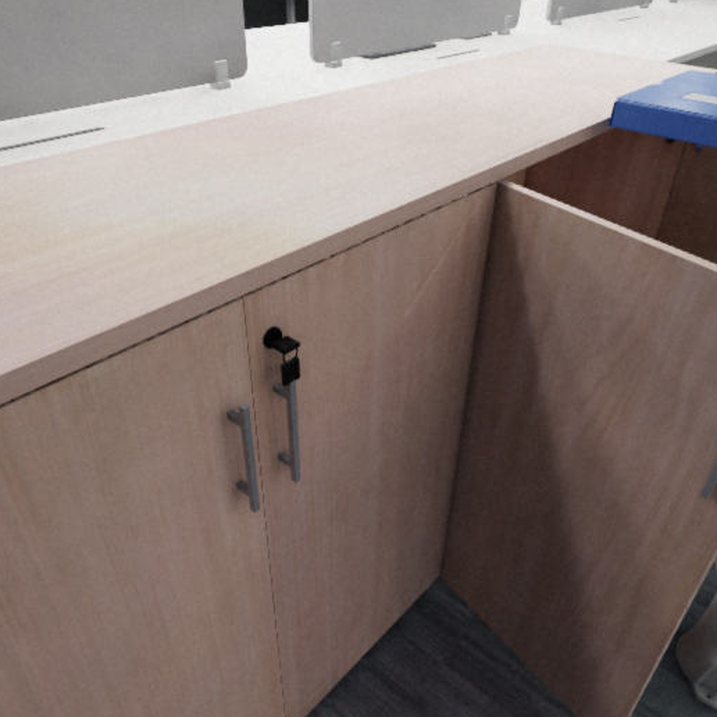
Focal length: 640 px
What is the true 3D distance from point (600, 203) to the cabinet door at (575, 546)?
~1.05 meters
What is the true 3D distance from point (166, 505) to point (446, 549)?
~0.78 meters
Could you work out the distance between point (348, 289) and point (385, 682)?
~0.82 meters
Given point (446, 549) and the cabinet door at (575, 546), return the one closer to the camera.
The cabinet door at (575, 546)
